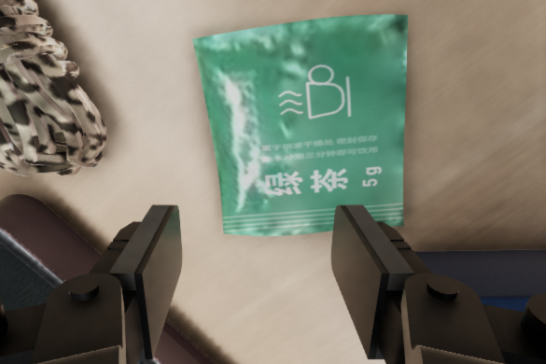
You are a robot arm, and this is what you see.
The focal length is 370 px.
To center point (472, 49) on the tool axis, the gripper moves 9.4 cm right and 5.1 cm up.
Aligning the claw with the green sachet at (335, 123) in the tool frame takes 3.6 cm right and 2.0 cm up.
Relative to the gripper, point (286, 102) is on the right.
